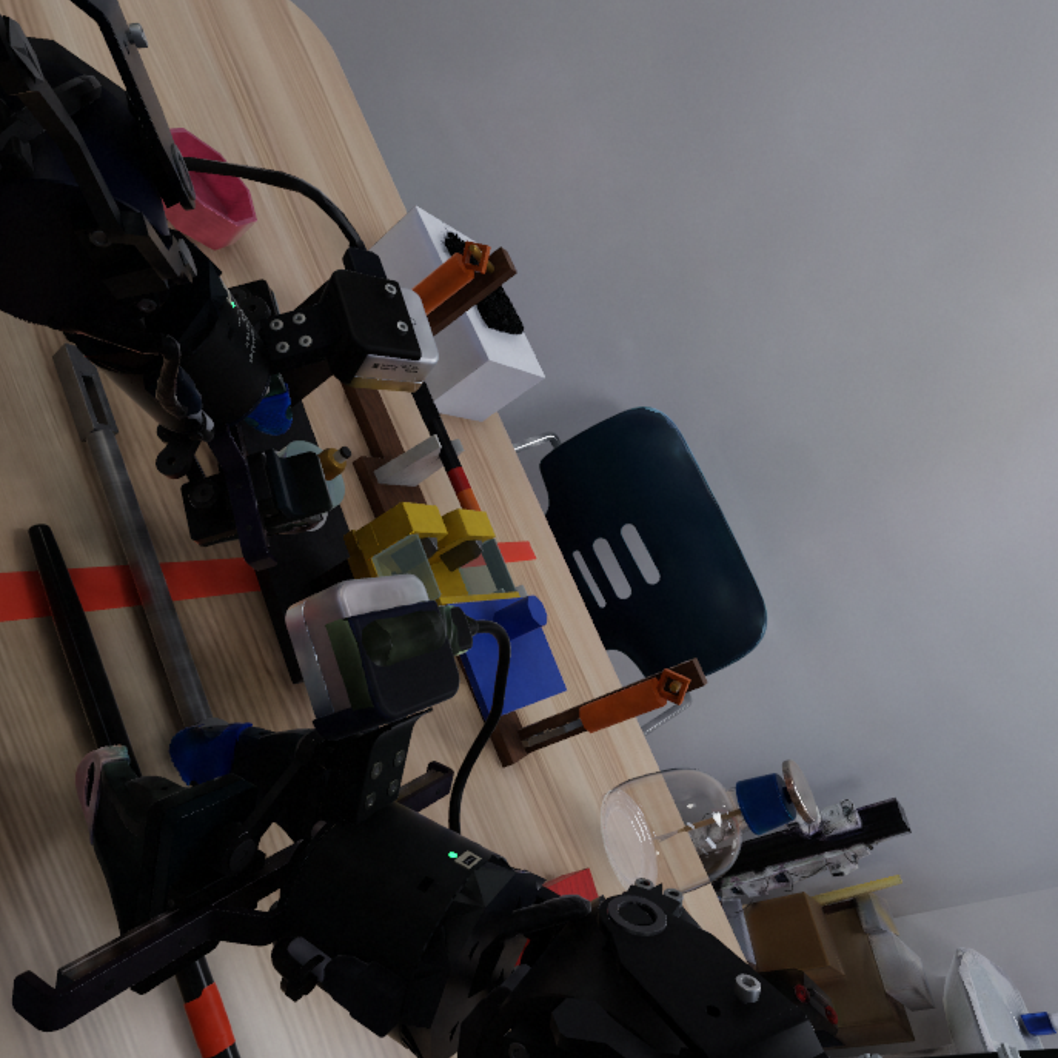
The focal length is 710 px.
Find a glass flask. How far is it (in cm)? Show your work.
Pixel: (689, 838)
Edges: (602, 854), (740, 808)
Size in the image = sqrt((740 - 602)^2 + (854 - 808)^2) = 145 px
Actual size ≈ 11.3 cm
Distance from the camera = focal length * actual size / size in the image = 710 * 11.3 / 145 = 55.3 cm
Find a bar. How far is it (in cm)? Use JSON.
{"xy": [85, 388], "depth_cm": 33.1}
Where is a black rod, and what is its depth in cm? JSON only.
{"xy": [219, 1041], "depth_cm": 26.0}
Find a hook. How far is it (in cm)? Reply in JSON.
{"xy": [613, 703], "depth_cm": 44.6}
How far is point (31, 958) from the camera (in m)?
0.235
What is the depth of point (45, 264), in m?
0.204
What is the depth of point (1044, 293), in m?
1.085
